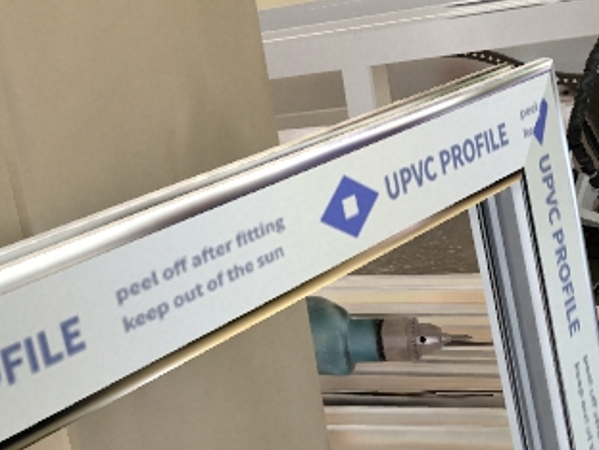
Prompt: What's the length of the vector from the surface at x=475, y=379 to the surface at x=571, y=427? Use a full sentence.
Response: The direct distance between the surface at x=475, y=379 and the surface at x=571, y=427 works out to 0.269 m.

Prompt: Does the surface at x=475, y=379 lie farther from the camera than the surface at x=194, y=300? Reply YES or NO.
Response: YES.

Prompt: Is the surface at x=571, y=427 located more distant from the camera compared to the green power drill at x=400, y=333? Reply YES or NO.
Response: NO.

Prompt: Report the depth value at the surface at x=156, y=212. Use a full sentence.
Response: The photo places the surface at x=156, y=212 at a depth of 0.307 m.

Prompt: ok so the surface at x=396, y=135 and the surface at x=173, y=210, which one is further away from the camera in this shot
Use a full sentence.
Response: Between the surface at x=173, y=210 and the surface at x=396, y=135, the one that lies farther from the camera is the surface at x=396, y=135.

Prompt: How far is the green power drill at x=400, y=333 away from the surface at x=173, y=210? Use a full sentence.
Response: The straight-line distance between the green power drill at x=400, y=333 and the surface at x=173, y=210 is 0.489 m.

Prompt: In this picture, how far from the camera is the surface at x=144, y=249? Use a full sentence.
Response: The camera sees the surface at x=144, y=249 at a depth of 0.303 m.

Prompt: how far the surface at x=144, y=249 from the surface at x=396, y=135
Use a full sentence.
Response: Taking depth into account, the surface at x=144, y=249 and the surface at x=396, y=135 are 0.149 m apart.

